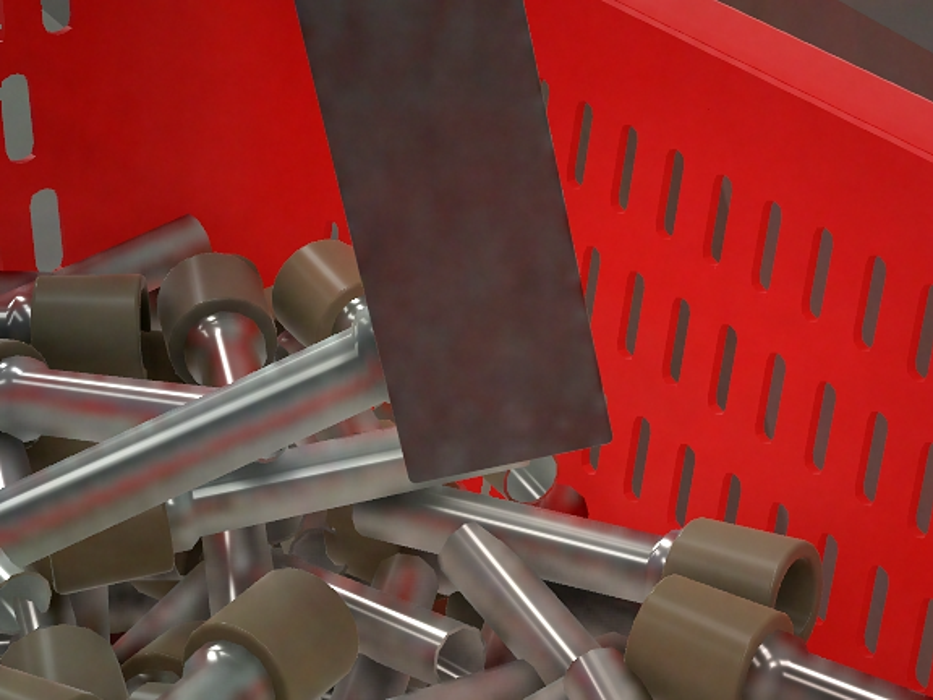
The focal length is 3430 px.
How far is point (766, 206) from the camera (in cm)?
60.7
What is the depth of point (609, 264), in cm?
64.4
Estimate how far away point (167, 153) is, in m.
0.737
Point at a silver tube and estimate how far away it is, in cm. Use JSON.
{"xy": [264, 410], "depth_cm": 49.8}
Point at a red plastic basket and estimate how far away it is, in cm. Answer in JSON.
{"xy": [792, 151], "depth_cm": 59.8}
